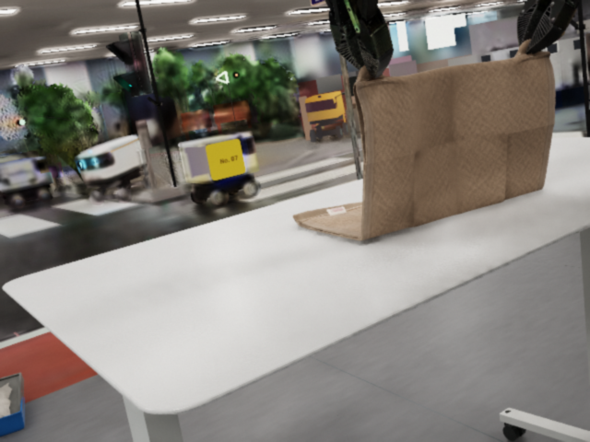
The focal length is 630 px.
> Please compute the straight-line distance between point column 185, row 390 and the towel at column 412, row 173.
18.0 inches
> Compute the depth of the towel at column 412, row 173 in camera coordinates.
32.7 inches
> From where the camera is, is point column 185, row 390 the more distant one compared to point column 490, row 127? True or false?
false
